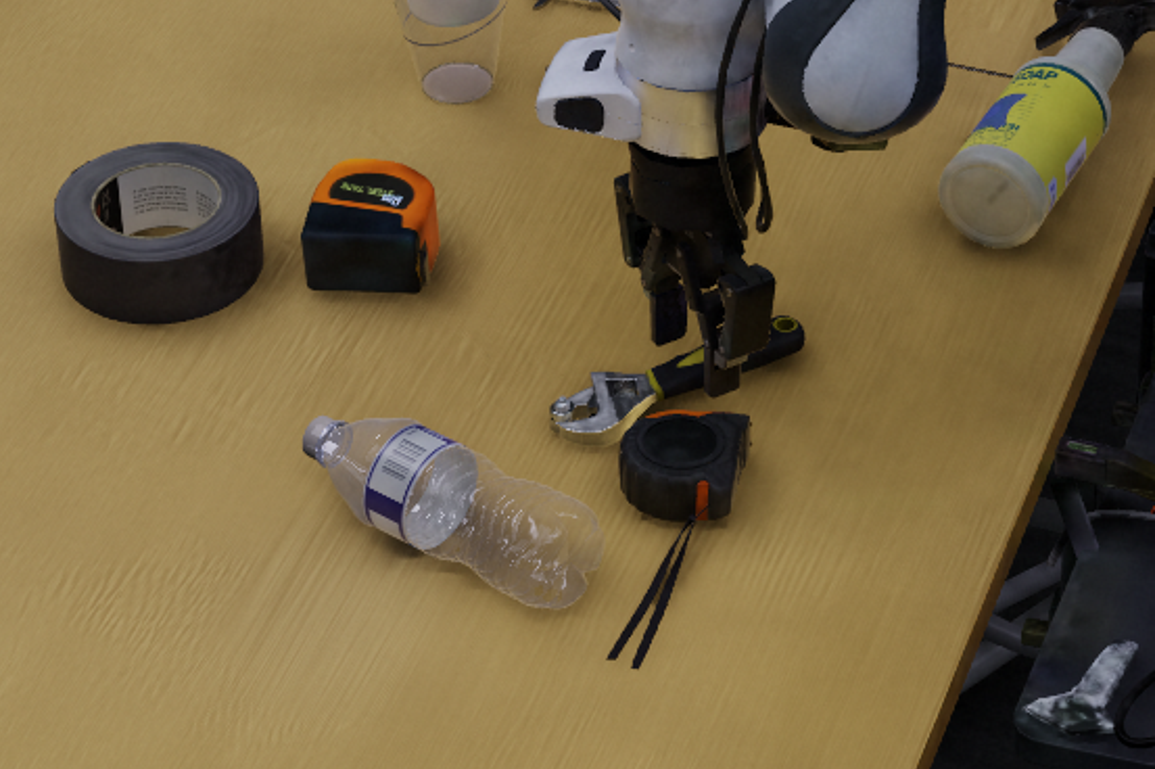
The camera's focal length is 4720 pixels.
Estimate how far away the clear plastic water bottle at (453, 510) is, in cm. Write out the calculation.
True size ≈ 6.5 cm
Edges: (431, 555), (482, 454)
Size in the image = √((482 − 431)² + (555 − 454)²) = 113 px
Distance from the camera = focal length × true size / size in the image = 4720 × 6.5 / 113 = 271.5 cm
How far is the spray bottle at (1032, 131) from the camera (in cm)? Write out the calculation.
True size ≈ 6.7 cm
Edges: (994, 102), (1080, 167)
Size in the image = √((1080 − 994)² + (167 − 102)²) = 108 px
Distance from the camera = focal length × true size / size in the image = 4720 × 6.7 / 108 = 292.8 cm
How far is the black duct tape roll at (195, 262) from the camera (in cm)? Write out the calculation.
True size ≈ 12.8 cm
Edges: (56, 232), (263, 232)
Size in the image = 263 − 56 = 207 px
Distance from the camera = focal length × true size / size in the image = 4720 × 12.8 / 207 = 291.9 cm
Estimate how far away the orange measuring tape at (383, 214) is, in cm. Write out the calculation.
True size ≈ 8.7 cm
Edges: (368, 292), (374, 159)
Size in the image = √((374 − 368)² + (292 − 159)²) = 133 px
Distance from the camera = focal length × true size / size in the image = 4720 × 8.7 / 133 = 308.8 cm
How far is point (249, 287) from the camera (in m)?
2.939
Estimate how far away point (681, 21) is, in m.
2.636
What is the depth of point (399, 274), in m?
2.917
